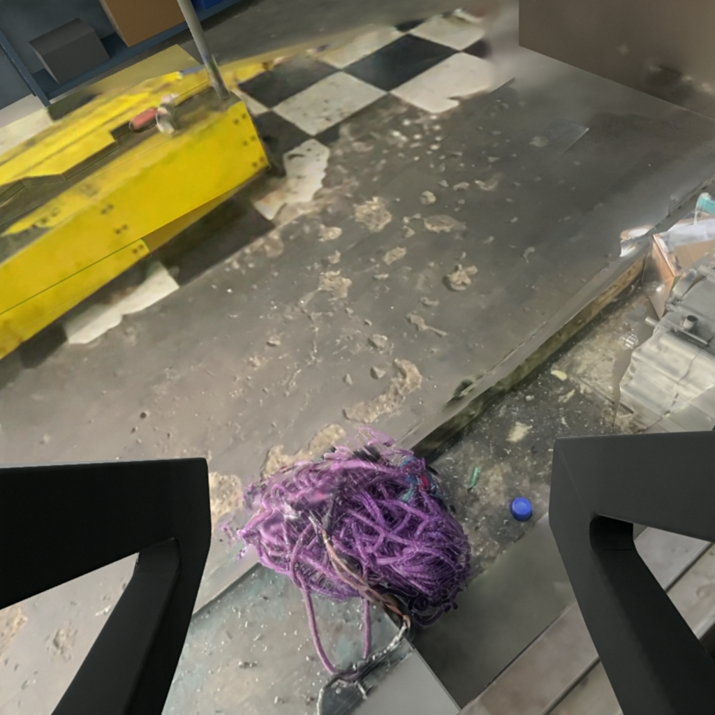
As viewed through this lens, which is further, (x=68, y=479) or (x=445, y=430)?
(x=445, y=430)

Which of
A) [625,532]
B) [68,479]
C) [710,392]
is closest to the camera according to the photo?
[68,479]

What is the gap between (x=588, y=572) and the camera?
0.072 meters

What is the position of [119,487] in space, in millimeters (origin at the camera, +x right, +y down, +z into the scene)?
(-24, 13, 55)

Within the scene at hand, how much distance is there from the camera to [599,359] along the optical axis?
0.976m

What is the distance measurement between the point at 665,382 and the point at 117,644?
0.816 meters

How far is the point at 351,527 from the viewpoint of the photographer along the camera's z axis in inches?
27.09

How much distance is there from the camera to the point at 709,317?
0.735 m

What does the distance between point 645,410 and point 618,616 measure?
83.5 centimetres

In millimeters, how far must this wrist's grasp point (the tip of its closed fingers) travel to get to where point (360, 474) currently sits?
664

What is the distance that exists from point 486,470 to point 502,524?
0.093 m

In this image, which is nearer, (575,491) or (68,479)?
(68,479)

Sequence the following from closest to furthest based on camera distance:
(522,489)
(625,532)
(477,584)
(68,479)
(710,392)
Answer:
(68,479)
(625,532)
(710,392)
(477,584)
(522,489)

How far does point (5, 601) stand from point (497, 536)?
0.864 m

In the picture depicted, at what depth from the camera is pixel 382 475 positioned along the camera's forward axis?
725 mm

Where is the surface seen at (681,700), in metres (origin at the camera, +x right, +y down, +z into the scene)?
(0.033, 0.035, 0.056)

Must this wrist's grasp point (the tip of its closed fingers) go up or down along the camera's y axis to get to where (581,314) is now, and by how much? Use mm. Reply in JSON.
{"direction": "up", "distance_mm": 99}

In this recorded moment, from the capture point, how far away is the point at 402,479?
73.0 centimetres

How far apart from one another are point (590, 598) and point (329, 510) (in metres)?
0.667

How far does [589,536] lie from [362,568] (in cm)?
65.8

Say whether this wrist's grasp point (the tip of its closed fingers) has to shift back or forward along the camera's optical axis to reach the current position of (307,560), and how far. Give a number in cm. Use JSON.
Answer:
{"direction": "forward", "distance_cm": 59.2}

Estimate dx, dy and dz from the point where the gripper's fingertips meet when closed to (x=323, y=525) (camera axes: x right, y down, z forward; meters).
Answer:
(-0.047, 0.193, 0.615)

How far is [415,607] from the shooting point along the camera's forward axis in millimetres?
686

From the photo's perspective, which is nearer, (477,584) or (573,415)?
(477,584)

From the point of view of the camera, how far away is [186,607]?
0.074m

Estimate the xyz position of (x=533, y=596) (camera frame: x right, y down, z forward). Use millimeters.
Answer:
(247, 335, 771)

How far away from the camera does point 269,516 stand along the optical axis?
2.380 feet
